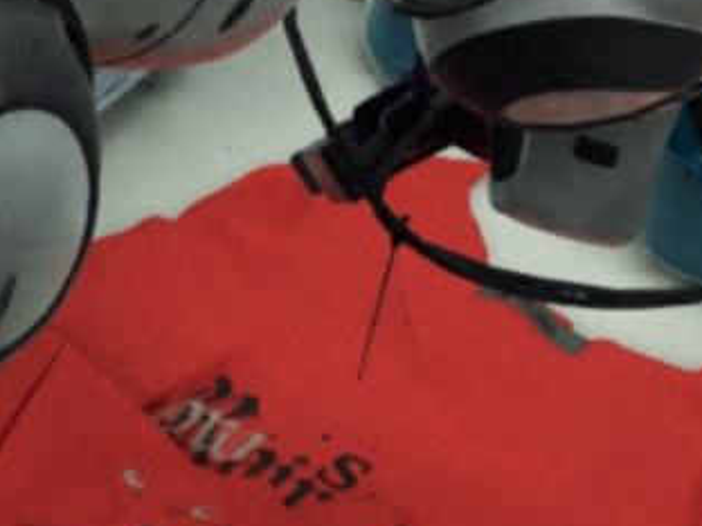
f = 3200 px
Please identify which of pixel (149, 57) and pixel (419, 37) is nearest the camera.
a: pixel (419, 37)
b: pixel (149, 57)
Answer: b
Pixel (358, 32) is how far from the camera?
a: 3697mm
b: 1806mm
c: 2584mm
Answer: b
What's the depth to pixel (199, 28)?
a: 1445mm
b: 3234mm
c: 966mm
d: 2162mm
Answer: c
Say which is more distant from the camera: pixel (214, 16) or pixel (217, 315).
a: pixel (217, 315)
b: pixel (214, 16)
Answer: a
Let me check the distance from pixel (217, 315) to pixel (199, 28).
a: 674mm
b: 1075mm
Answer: a
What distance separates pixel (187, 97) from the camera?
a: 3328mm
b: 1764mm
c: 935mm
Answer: b
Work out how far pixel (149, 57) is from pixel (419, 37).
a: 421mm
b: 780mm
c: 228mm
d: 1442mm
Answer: c
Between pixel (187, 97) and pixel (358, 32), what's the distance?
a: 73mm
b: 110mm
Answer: b
